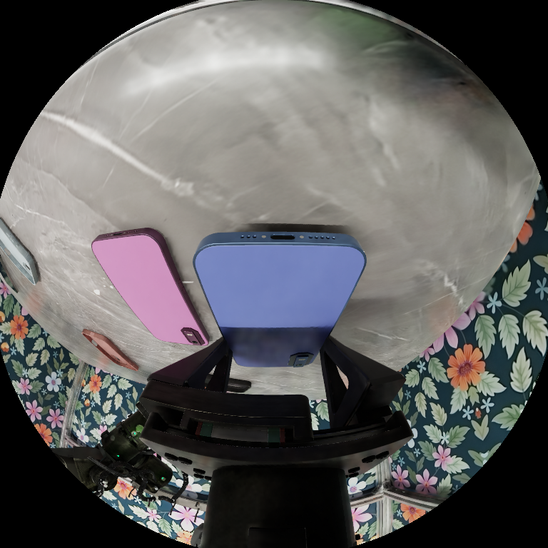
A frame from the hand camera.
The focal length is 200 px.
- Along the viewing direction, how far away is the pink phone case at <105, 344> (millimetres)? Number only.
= 259
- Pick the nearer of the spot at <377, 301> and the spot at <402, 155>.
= spot at <402, 155>
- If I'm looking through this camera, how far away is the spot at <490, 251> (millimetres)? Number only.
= 112
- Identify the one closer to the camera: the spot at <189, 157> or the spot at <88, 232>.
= spot at <189, 157>
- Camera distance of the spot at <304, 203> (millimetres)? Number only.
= 98
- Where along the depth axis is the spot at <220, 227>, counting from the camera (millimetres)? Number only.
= 109
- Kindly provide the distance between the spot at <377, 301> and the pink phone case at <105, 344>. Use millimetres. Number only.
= 442
